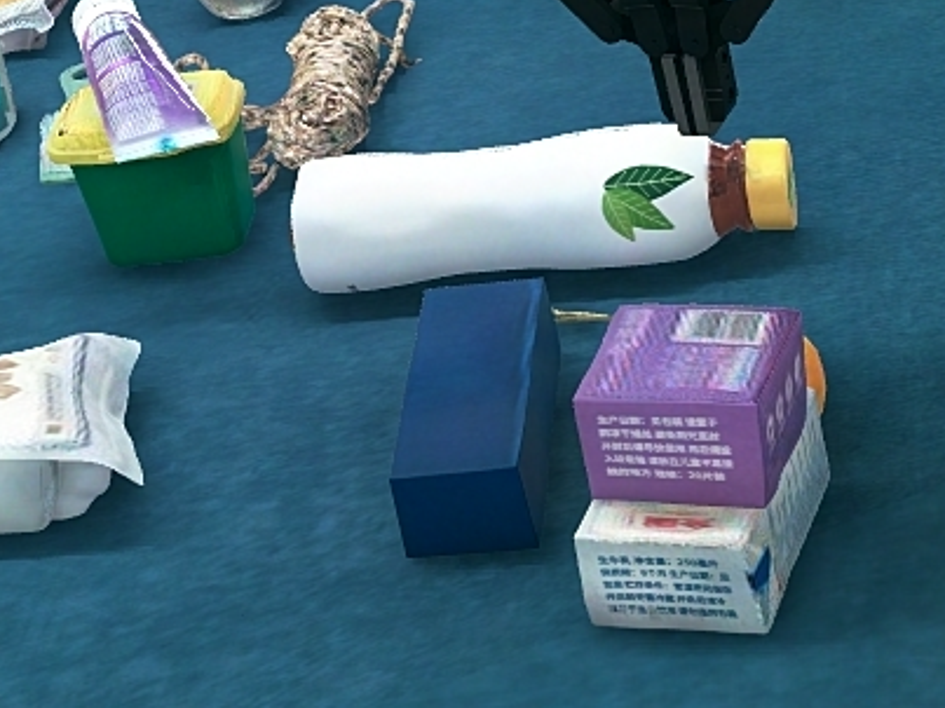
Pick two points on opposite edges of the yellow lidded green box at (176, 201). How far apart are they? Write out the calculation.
True span ≈ 7.9 cm
Endpoints: (93, 225), (250, 180)
Span in the image = √((250 − 93)² + (225 − 180)²) = 163 px
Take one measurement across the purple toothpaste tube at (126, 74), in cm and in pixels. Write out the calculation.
True span ≈ 3.9 cm
Endpoints: (91, 86), (170, 60)
Span in the image = √((170 − 91)² + (86 − 60)²) = 83 px
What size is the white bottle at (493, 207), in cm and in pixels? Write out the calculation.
True span ≈ 20.1 cm
Endpoints: (290, 227), (745, 184)
Span in the image = √((745 − 290)² + (227 − 184)²) = 457 px
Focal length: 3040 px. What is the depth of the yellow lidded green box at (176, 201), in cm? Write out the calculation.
Depth = focal length × true span ÷ span in the image = 3040 × 7.9 ÷ 163 = 147.3 cm
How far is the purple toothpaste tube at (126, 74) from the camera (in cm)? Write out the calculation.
Depth = focal length × true span ÷ span in the image = 3040 × 3.9 ÷ 83 = 142.8 cm
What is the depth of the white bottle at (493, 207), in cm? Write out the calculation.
Depth = focal length × true span ÷ span in the image = 3040 × 20.1 ÷ 457 = 133.7 cm
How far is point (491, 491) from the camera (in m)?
1.14
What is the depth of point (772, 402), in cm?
106.7
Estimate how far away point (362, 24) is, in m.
1.61
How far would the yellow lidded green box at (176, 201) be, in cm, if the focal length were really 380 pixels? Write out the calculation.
Depth = focal length × true span ÷ span in the image = 380 × 7.9 ÷ 163 = 18.4 cm
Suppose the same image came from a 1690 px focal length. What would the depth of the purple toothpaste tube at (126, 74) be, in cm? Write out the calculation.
Depth = focal length × true span ÷ span in the image = 1690 × 3.9 ÷ 83 = 79.4 cm
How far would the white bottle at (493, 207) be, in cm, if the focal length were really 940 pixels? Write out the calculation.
Depth = focal length × true span ÷ span in the image = 940 × 20.1 ÷ 457 = 41.3 cm
